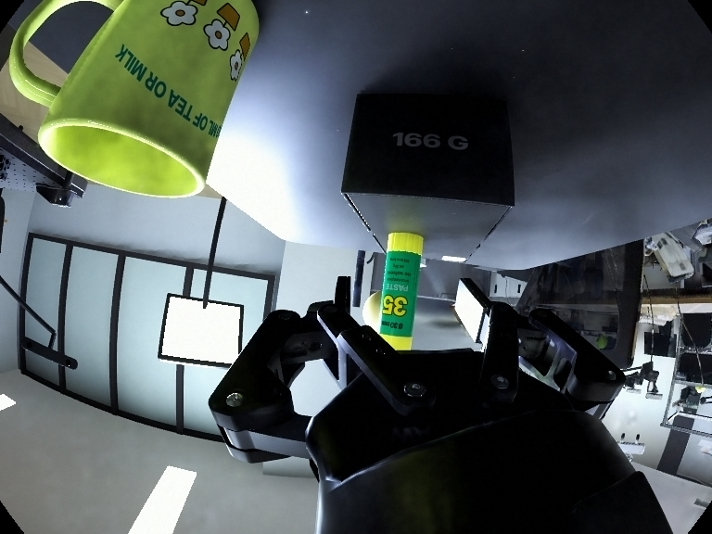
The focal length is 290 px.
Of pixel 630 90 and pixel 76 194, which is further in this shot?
pixel 76 194

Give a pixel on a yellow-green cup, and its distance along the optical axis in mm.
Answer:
(160, 54), 68 mm

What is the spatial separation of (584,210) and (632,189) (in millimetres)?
85

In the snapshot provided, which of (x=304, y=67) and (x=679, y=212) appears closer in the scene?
(x=304, y=67)

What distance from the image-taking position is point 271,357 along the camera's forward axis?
92 mm

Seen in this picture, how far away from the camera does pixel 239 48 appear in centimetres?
10.2

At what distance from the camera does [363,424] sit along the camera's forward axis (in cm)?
6.8

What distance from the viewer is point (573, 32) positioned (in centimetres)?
8.2

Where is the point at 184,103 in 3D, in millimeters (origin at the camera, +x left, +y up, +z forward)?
(62, 59, 81)

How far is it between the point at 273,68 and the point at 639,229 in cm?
48.0

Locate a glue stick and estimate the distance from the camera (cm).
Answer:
(403,299), 23.2 cm

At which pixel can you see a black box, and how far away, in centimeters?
(451,159), 15.5 centimeters

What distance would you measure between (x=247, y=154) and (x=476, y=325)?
0.905ft

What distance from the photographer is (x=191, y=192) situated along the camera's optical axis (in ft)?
0.41

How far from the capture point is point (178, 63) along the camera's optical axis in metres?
0.07

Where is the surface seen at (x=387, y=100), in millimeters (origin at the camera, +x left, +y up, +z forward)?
(-21, 108, 170)

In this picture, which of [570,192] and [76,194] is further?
[76,194]

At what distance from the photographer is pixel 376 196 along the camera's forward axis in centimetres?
16.5

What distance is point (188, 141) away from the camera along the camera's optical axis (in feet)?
0.29

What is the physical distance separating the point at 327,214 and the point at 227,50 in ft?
1.30
